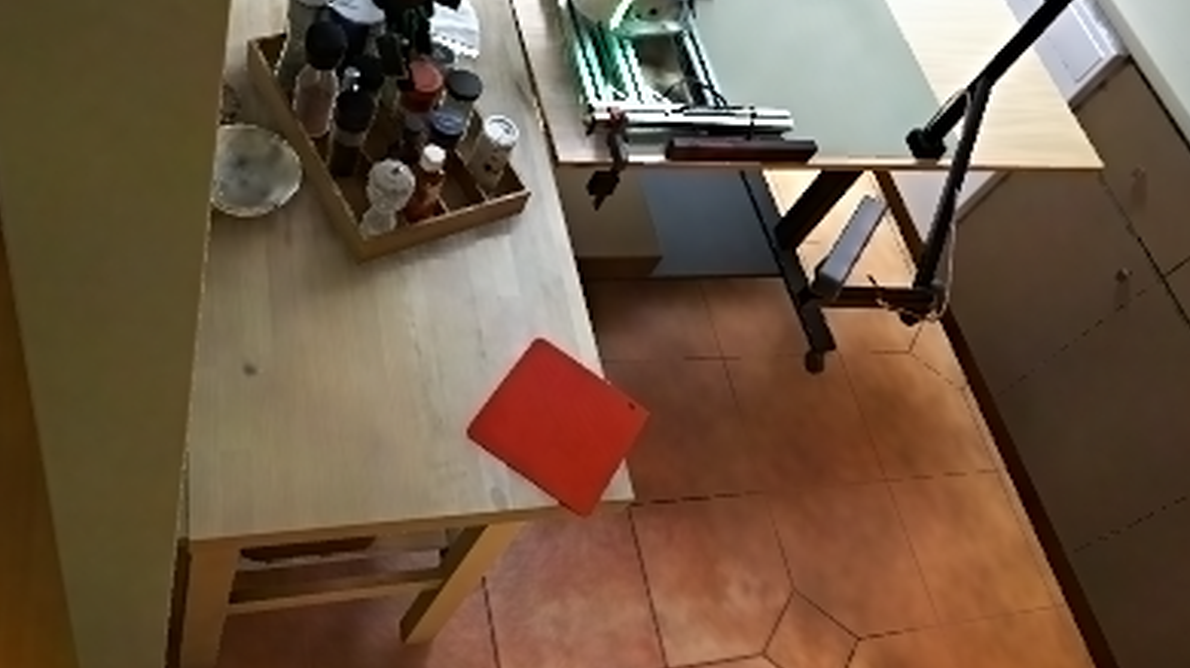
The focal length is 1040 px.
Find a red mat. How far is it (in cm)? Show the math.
Position in the image: (581, 437)
Endpoints: (500, 384), (619, 467)
Span in the image = √((619 - 500)² + (467 - 384)²) = 145 px
Physical span ≈ 18.5 cm
Depth = focal length × physical span / span in the image = 1040 × 18.5 / 145 = 132.7 cm
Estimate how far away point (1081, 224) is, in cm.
250.7
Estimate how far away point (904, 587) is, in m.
2.478
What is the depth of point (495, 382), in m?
1.346
